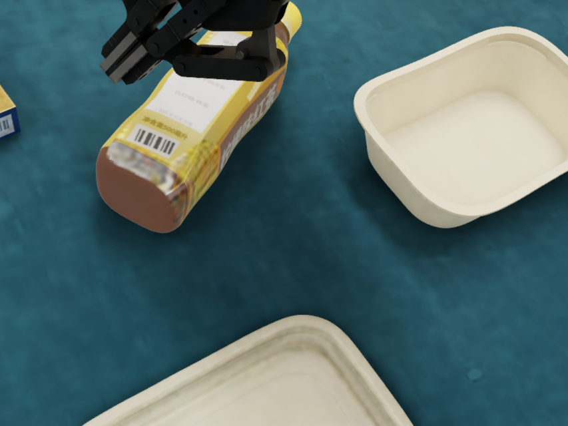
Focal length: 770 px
Is it pixel (167,196) or pixel (425,154) that's farther from the camera? -> pixel (425,154)
is pixel (122,403) nearer to camera compared to the cream food container at (429,127)
True or false? -> True
How far is pixel (372,86) away from the cream food container at (429,127), in centimetres? -> 7.8
